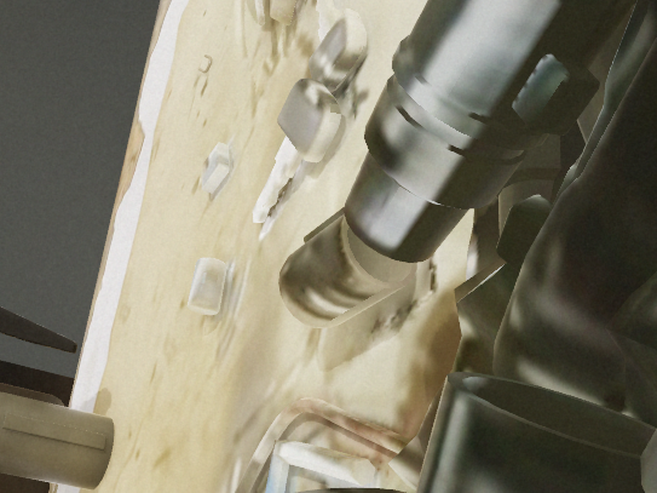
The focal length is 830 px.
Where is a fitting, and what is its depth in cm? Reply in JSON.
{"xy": [80, 459], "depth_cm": 26.5}
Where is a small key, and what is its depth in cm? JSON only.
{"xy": [312, 119], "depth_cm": 20.2}
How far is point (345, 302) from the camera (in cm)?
15.7
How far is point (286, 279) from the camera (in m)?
0.165
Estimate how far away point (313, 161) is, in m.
0.205
